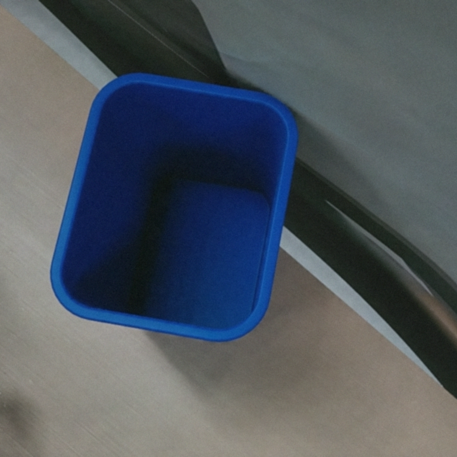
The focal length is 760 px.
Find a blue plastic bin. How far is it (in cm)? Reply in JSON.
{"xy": [153, 181], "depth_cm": 93.4}
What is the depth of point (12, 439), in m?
0.88
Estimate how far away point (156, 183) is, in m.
0.94
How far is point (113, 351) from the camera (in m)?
0.90
